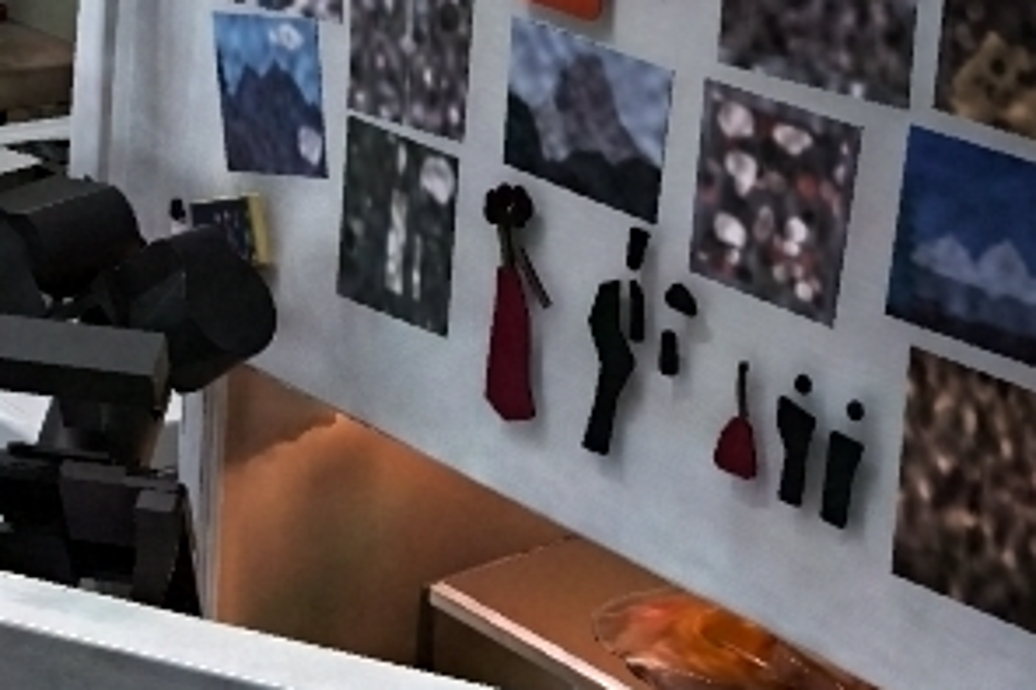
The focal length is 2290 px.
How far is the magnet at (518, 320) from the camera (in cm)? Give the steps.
True span ≈ 11.3 cm
Edge pixels: (518, 185), (518, 420)
Apparent span = 420 - 185 = 235 px
Distance = focal length · true span / apparent span = 2290 · 11.3 / 235 = 110.1 cm
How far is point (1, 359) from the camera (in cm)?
104.1
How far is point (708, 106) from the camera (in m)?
0.97
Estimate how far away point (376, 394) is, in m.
1.17
